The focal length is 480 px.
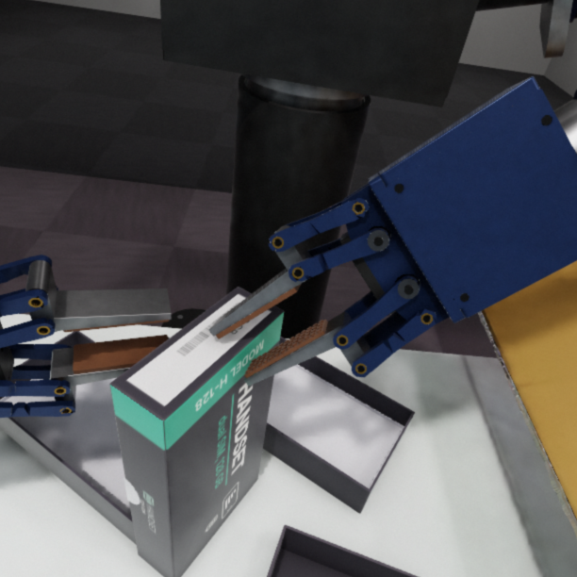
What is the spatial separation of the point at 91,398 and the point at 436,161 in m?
0.38

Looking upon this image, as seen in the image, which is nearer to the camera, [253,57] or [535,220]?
[535,220]

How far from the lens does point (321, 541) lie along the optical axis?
35.4 cm

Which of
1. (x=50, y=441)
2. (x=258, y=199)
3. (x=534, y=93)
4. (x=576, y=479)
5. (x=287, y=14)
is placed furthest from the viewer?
(x=258, y=199)

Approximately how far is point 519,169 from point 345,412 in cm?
32.5

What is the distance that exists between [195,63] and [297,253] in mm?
330

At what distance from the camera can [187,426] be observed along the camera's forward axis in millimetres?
253

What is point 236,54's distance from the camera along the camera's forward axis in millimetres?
474

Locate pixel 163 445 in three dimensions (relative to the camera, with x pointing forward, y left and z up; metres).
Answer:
(0.242, 0.063, -0.079)

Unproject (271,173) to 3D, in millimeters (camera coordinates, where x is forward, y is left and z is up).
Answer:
(565, 20, 135)

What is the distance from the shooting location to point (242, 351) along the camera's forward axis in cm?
27.3

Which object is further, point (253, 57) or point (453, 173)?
point (253, 57)

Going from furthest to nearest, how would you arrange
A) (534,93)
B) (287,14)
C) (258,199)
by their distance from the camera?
(258,199) > (287,14) > (534,93)

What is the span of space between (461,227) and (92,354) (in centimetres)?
21.2

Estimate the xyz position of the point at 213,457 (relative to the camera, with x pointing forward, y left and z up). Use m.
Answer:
(0.306, 0.048, -0.108)

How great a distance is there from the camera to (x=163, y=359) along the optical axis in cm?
25.9

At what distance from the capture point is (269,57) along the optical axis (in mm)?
473

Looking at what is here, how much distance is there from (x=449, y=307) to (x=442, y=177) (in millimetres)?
62

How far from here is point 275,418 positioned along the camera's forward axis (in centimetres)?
46.3

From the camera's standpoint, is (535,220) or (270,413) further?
(270,413)

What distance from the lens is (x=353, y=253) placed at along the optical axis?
0.24 m

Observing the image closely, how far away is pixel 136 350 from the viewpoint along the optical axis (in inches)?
11.20

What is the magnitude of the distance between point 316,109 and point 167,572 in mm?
452
